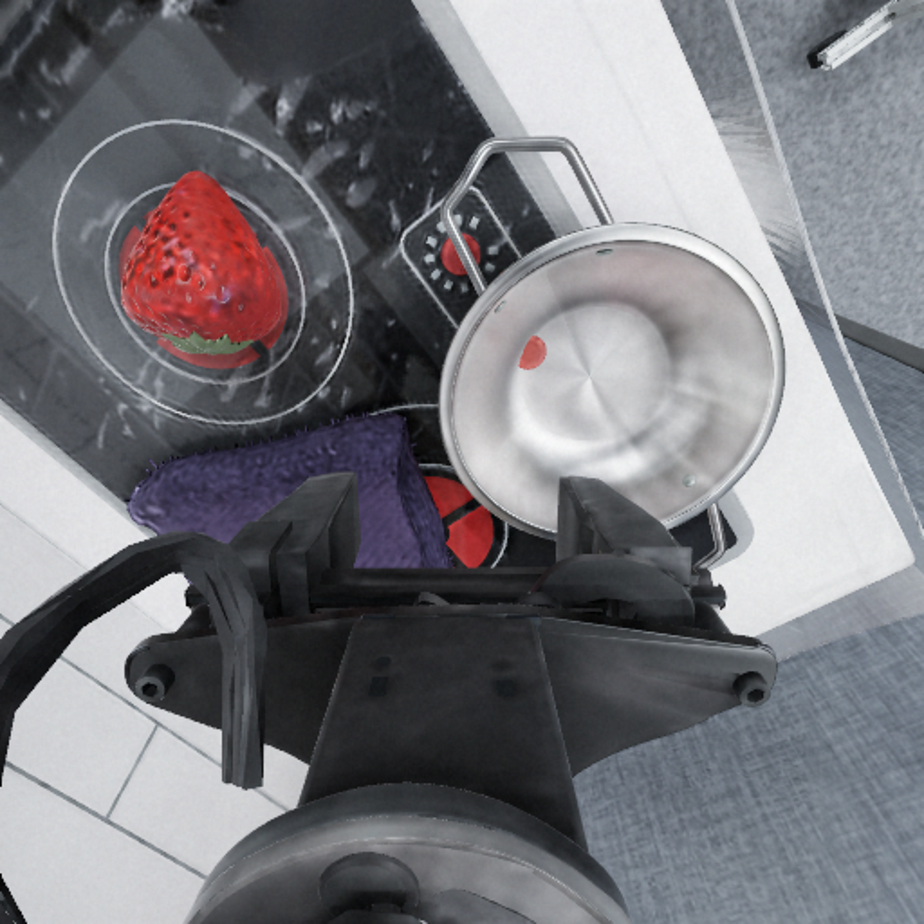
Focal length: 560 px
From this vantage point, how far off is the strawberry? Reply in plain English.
The depth is 14 cm.
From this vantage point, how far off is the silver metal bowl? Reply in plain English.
The depth is 19 cm.
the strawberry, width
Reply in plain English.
Approximately 4 cm.
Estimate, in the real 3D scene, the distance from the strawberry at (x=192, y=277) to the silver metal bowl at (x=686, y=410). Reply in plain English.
Estimated: 15 cm.
